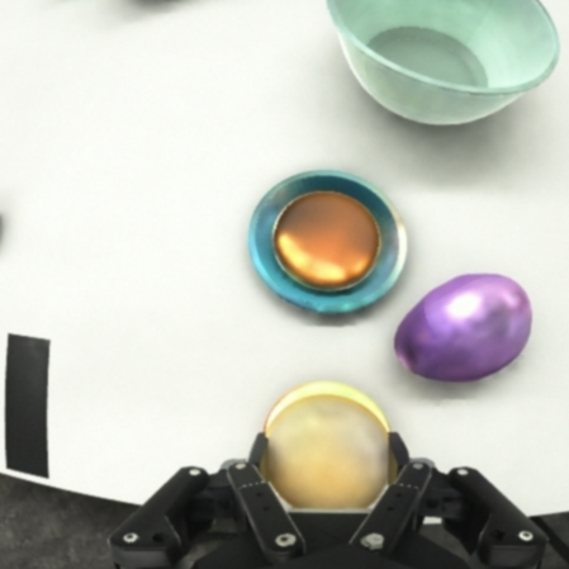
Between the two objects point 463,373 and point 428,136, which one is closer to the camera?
point 463,373

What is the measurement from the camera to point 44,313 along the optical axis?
0.290 metres

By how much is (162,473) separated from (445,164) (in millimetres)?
294

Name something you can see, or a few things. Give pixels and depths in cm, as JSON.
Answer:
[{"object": "shiny orange disc", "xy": [344, 228], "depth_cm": 25.9}, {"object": "purple toy vegetable", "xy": [449, 321], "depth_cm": 20.1}, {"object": "pale green bowl", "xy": [436, 47], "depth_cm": 30.8}]

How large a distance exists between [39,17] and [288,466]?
54.7cm

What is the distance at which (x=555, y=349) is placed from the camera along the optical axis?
24.6 cm

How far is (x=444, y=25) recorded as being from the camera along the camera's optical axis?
0.300 meters

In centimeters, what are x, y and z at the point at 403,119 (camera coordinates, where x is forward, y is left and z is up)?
(29.6, -8.8, 12.7)

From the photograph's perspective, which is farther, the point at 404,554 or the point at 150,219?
the point at 150,219

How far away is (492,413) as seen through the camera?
242 mm

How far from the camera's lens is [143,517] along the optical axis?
0.120 metres

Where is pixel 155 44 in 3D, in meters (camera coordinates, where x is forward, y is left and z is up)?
(0.341, 0.124, 0.224)

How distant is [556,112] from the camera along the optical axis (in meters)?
0.289

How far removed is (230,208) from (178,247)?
45 millimetres

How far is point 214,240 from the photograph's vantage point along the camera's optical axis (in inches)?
11.32

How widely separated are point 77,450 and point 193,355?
0.115 m

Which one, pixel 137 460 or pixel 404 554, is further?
pixel 137 460

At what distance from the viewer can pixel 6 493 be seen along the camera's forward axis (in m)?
1.033
